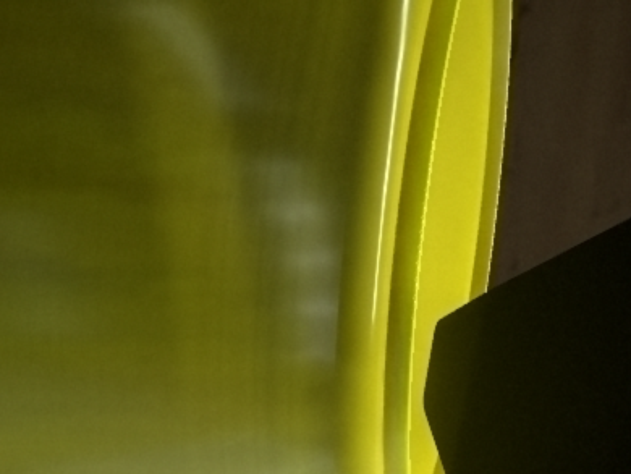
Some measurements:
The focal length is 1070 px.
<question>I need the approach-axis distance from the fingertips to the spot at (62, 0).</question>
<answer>0.9 inches</answer>
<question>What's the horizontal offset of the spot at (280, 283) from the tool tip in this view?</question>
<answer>right 0.8 inches</answer>
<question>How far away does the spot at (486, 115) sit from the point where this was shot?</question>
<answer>8.3 inches</answer>
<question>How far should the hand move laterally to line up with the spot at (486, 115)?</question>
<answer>right 2.8 inches</answer>
